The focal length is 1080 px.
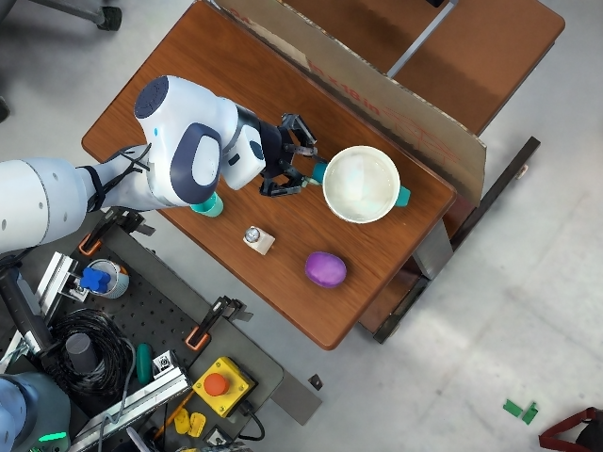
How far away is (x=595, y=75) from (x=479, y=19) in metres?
0.684

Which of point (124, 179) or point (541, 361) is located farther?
point (541, 361)

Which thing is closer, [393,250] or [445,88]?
[393,250]

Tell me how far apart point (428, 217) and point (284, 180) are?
25.8cm

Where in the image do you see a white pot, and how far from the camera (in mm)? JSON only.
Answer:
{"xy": [348, 180], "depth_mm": 1787}

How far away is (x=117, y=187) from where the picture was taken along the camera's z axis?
1539 mm

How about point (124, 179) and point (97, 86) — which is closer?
point (124, 179)

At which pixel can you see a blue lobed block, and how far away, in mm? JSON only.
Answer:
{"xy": [93, 283], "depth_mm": 1840}

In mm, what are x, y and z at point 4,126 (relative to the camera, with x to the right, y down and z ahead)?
(-782, -262, 2836)

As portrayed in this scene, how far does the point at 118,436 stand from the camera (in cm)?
187.8

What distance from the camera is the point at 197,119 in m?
1.502

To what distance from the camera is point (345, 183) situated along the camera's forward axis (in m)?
1.786

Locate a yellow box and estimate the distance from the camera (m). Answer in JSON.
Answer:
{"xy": [221, 379], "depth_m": 1.768}

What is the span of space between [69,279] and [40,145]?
38.63 inches

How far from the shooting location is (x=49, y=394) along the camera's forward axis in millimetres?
1808

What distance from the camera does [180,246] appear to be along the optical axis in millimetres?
2673

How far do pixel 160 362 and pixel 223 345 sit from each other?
0.370 feet

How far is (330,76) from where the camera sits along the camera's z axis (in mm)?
1874

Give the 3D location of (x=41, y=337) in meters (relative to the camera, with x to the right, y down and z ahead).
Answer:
(-0.445, 0.191, 1.846)

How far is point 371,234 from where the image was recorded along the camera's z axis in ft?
5.967
